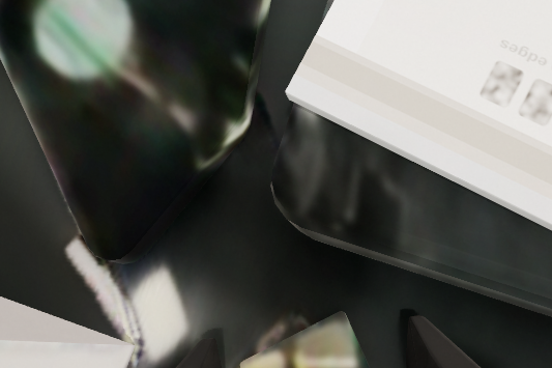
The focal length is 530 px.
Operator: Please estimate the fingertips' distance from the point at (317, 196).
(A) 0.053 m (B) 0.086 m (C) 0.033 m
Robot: C
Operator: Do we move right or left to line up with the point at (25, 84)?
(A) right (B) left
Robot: B
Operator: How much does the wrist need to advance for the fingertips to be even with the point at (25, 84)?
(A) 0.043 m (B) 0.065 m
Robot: A
